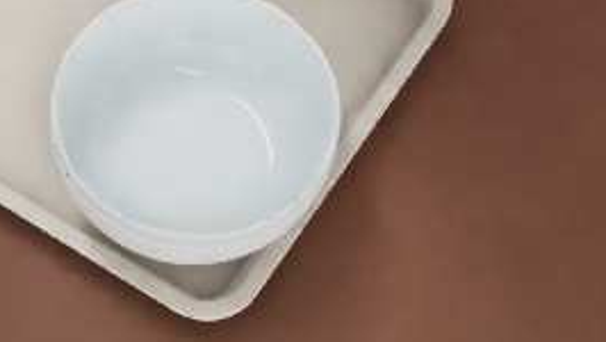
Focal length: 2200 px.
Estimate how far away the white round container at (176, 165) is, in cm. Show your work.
Actual size ≈ 12.1 cm
Edge pixels: (50, 124), (338, 124)
Size in pixels = 338 - 50 = 288 px
Distance = focal length × actual size / size in pixels = 2200 × 12.1 / 288 = 92.4 cm
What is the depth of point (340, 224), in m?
0.960
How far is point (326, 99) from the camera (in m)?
0.932
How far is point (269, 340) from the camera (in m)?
0.928
